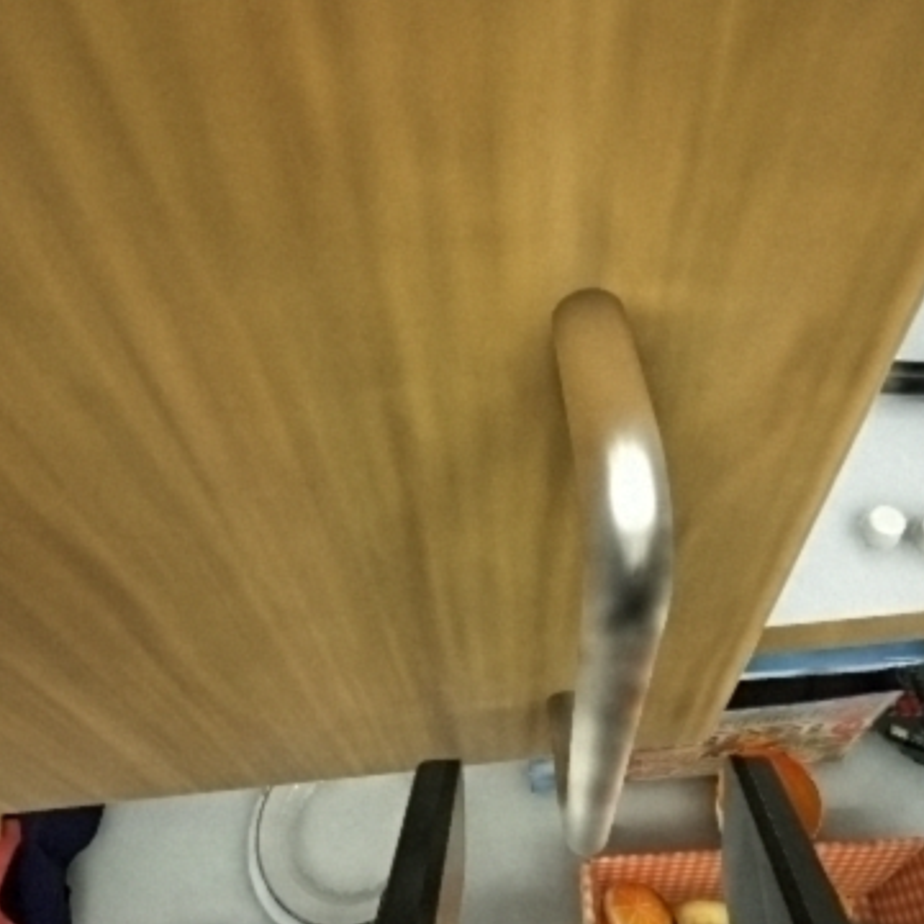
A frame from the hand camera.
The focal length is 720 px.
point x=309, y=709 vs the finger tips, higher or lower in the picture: Higher.
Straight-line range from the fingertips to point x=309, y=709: 6.6 centimeters.
